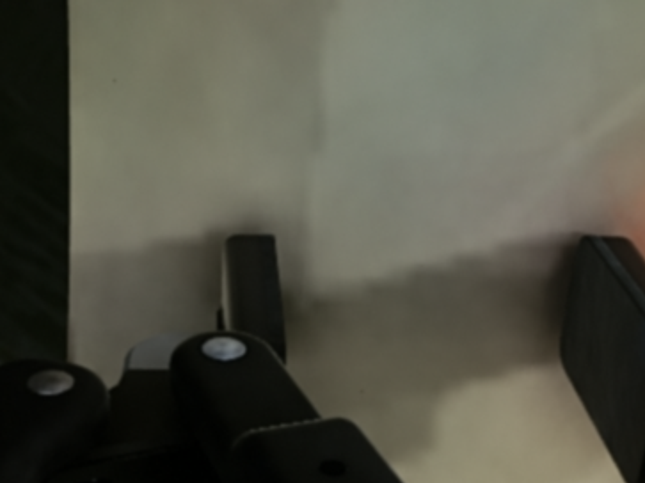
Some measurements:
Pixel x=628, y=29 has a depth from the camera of 16 cm.
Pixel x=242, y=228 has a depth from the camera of 17 cm.
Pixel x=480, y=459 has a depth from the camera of 19 cm.
